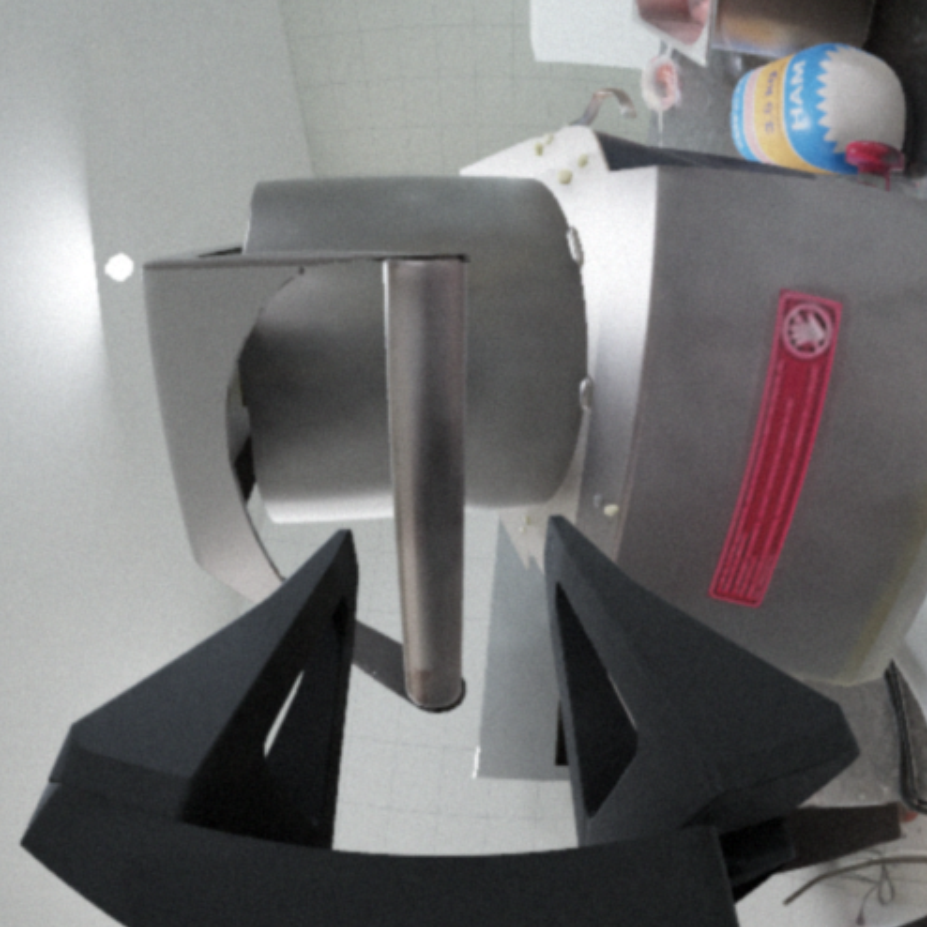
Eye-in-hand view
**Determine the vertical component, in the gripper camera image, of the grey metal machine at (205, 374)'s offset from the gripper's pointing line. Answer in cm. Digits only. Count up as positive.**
2.0

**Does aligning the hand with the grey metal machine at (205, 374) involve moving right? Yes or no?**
no

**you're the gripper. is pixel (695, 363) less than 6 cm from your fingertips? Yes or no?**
no

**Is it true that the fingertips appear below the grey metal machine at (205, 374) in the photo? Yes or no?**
yes

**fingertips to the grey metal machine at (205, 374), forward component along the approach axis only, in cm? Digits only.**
4.6

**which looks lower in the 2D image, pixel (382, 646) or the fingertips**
pixel (382, 646)

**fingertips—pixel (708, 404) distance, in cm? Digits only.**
11.0

